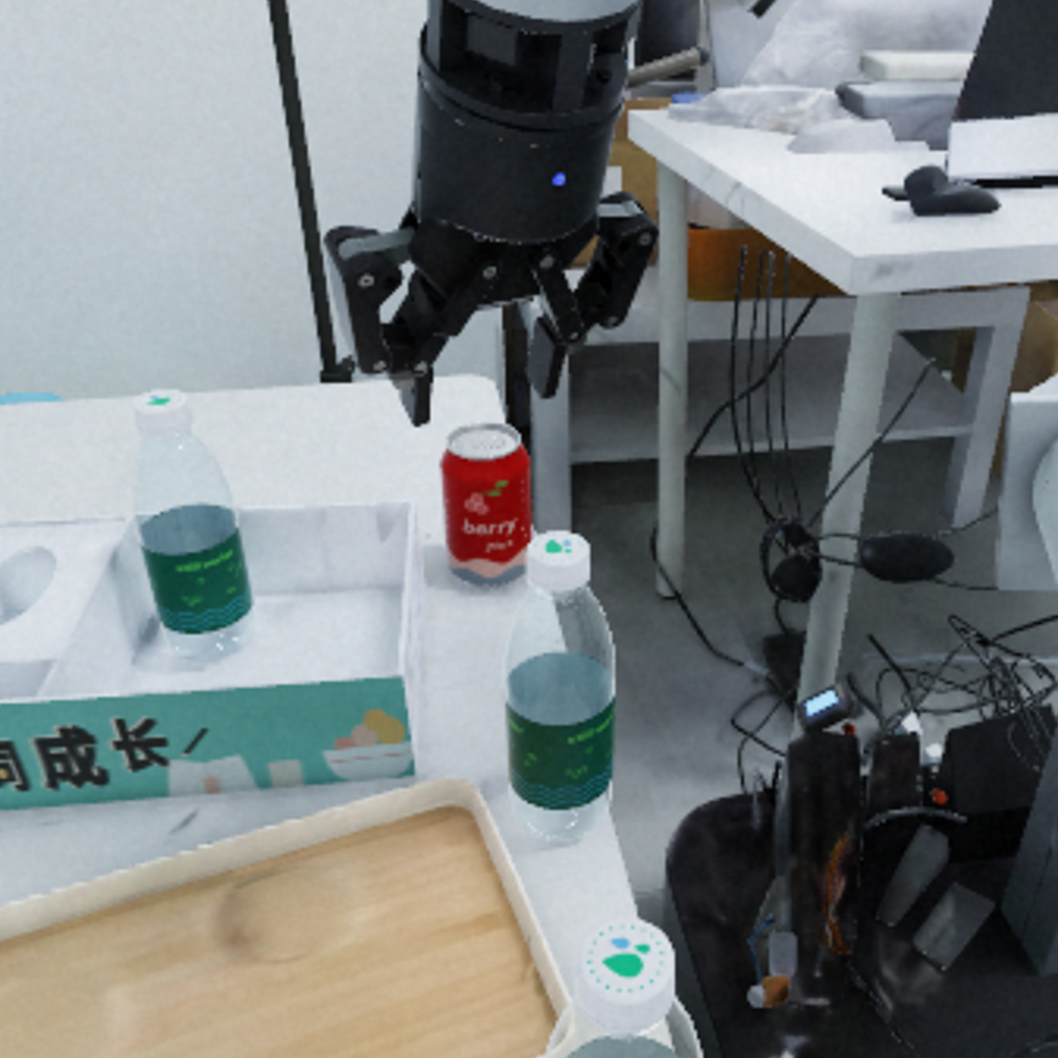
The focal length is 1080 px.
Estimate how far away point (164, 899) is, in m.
0.571
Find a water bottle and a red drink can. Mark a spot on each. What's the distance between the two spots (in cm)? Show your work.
Water bottle: pixel (167, 522), depth ≈ 66.6 cm
Red drink can: pixel (488, 522), depth ≈ 78.8 cm
Offset across the image ≈ 17.6 cm
Depth offset = 78.8 − 66.6 = 12.2 cm
Distance = √(offset across the image² + depth offset²) = √(17.6² + 12.2²) = 21.4 cm
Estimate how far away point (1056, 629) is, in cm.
169.7
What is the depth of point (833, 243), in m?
0.935
